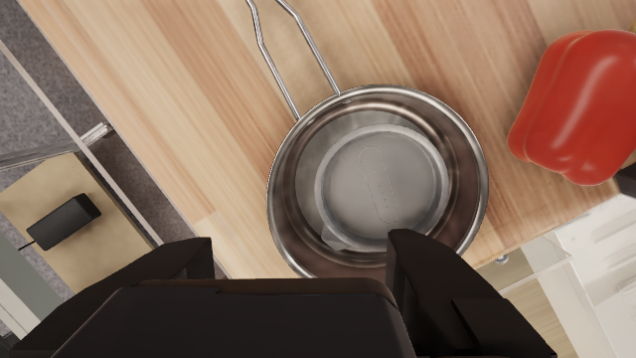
pixel (475,0) z-depth	6 in
additional distance pixel (9,173) beyond the red bell pepper at (565,118)	27 in
camera-to-pixel (568,68) distance	5 in
